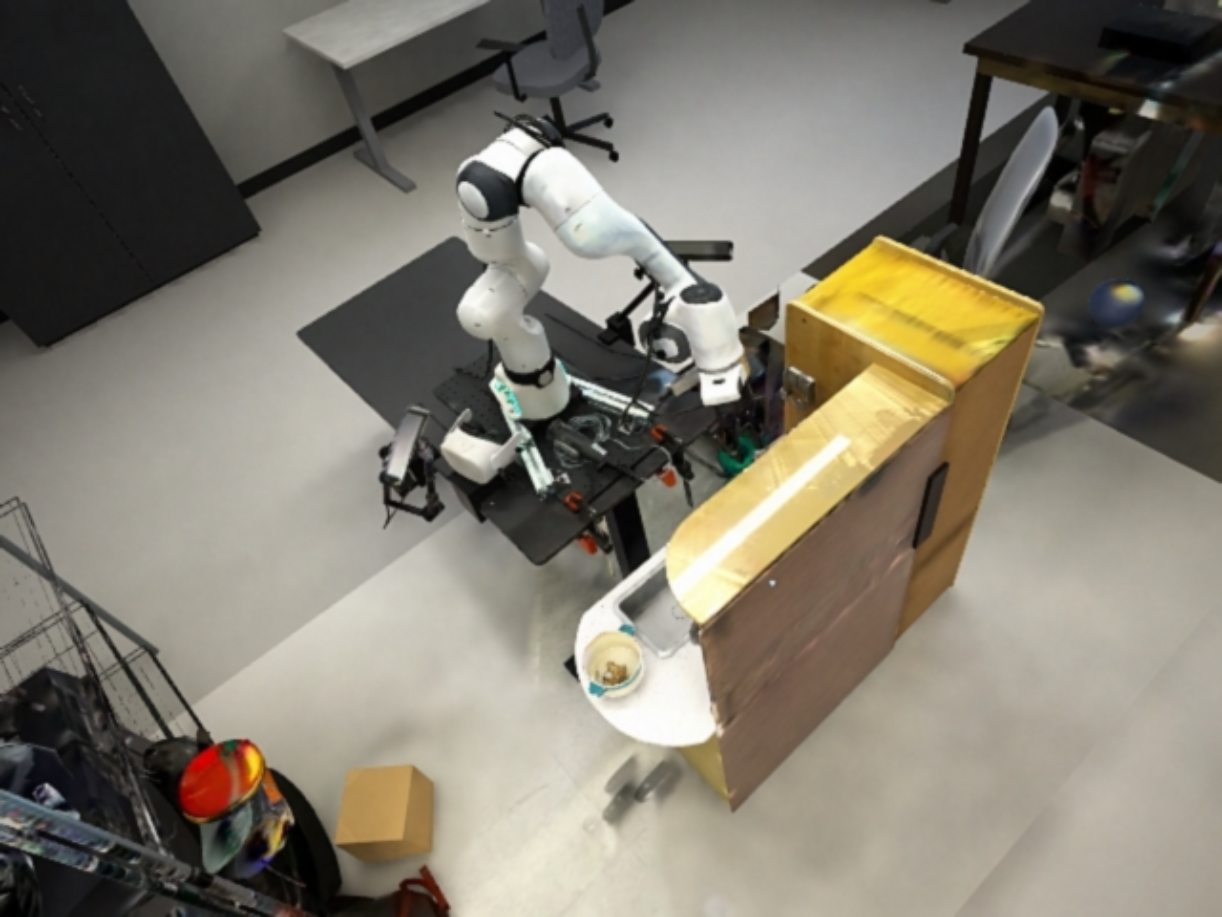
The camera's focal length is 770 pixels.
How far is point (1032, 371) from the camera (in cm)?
267.4
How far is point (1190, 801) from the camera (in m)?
1.78
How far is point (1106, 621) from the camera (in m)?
2.08
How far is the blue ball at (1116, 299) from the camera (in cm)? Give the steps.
Real span: about 16.2 cm
Edges: (1116, 278), (1116, 326)
Apparent span = 326 - 278 = 48 px
Depth = focal length * real span / apparent span = 770 * 16.2 / 48 = 259.9 cm
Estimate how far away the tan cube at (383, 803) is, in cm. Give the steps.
Real span: about 23.6 cm
Edges: (383, 766), (383, 861)
Apparent span = 861 - 766 = 95 px
Depth = focal length * real span / apparent span = 770 * 23.6 / 95 = 191.3 cm
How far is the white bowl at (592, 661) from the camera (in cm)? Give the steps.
Real span: about 13.5 cm
Edges: (604, 632), (621, 694)
Apparent span = sqrt((621 - 604)^2 + (694 - 632)^2) = 64 px
Depth = focal length * real span / apparent span = 770 * 13.5 / 64 = 162.4 cm
